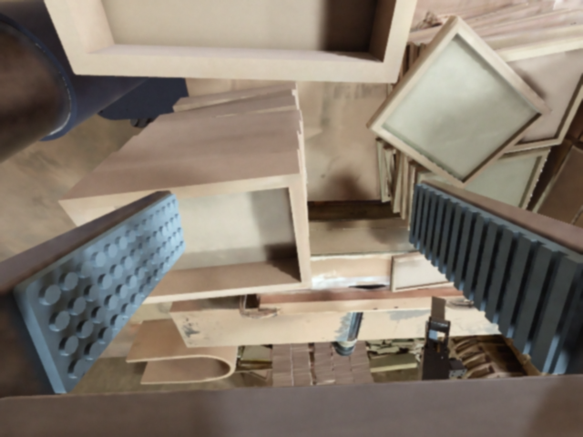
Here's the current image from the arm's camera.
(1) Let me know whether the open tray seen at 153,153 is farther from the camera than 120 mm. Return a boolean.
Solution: True
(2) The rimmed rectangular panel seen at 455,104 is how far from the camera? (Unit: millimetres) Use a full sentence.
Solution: The distance from the camera to the rimmed rectangular panel seen at 455,104 is 329 mm.
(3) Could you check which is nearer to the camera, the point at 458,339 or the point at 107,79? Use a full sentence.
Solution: Comparing how far the point at 458,339 and the point at 107,79 are from the camera, the nearer is the point at 107,79.
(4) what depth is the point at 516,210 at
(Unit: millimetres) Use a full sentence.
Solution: From the look of it, the point at 516,210 is 63 mm from the camera.
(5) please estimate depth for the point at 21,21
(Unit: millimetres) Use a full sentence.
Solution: In camera coordinates, the point at 21,21 has a depth of 319 mm.
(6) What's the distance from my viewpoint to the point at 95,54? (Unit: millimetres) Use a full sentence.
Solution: The point at 95,54 lies at roughly 146 mm from the camera.
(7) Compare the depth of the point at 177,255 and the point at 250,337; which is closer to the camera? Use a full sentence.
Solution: Comparing how far the point at 177,255 and the point at 250,337 are from the camera, the nearer is the point at 177,255.
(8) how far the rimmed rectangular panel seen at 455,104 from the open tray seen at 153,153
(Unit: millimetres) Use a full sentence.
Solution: Going straight from the rimmed rectangular panel seen at 455,104 to the open tray seen at 153,153 covers 336 mm.
